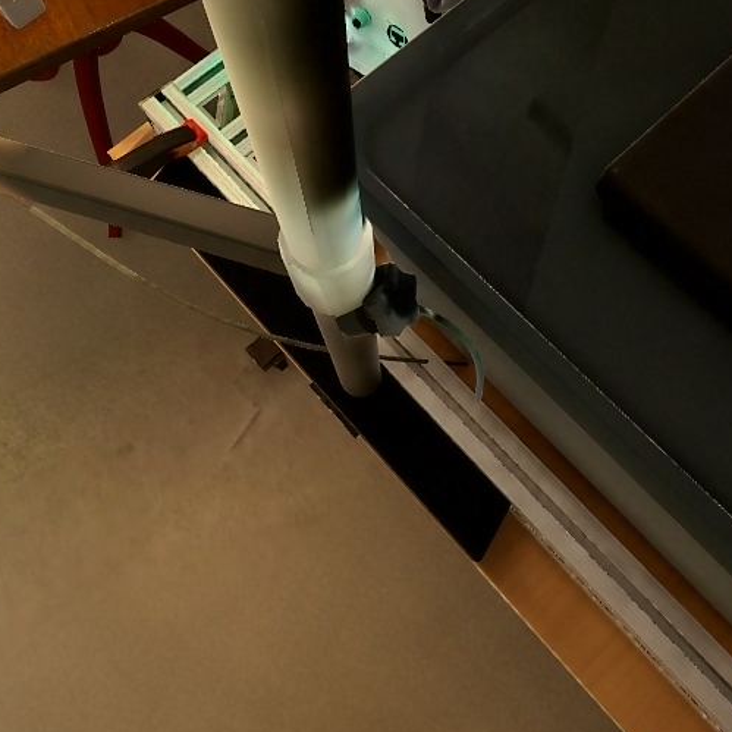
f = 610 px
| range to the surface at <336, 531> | 127 cm |
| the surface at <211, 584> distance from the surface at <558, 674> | 69 cm |
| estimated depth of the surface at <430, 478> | 48 cm |
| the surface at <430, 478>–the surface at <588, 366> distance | 18 cm |
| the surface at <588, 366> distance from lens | 34 cm |
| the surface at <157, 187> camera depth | 28 cm |
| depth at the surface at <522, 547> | 50 cm |
